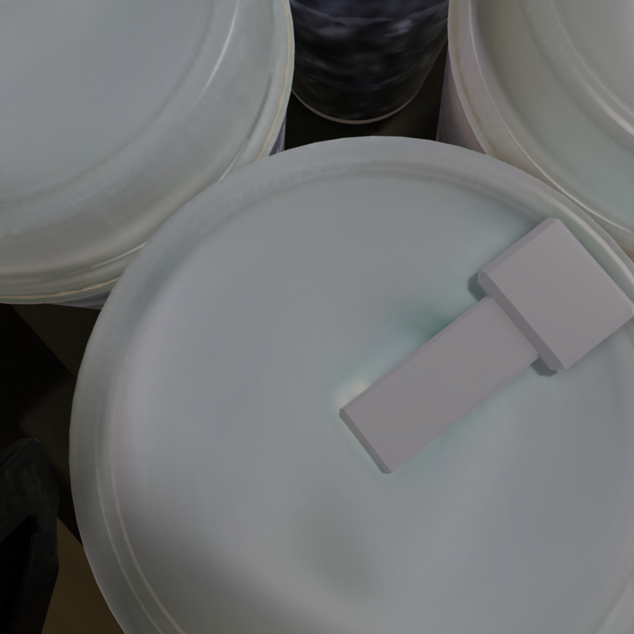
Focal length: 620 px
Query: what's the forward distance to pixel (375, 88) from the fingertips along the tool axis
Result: roughly 14.1 centimeters
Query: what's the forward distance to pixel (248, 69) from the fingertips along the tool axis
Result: roughly 2.6 centimeters
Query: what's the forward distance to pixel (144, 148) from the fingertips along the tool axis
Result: roughly 1.1 centimeters
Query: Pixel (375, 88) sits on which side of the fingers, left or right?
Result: right
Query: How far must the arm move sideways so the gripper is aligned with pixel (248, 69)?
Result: 1.3 centimeters left
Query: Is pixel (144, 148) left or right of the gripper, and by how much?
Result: 2.6 centimeters left
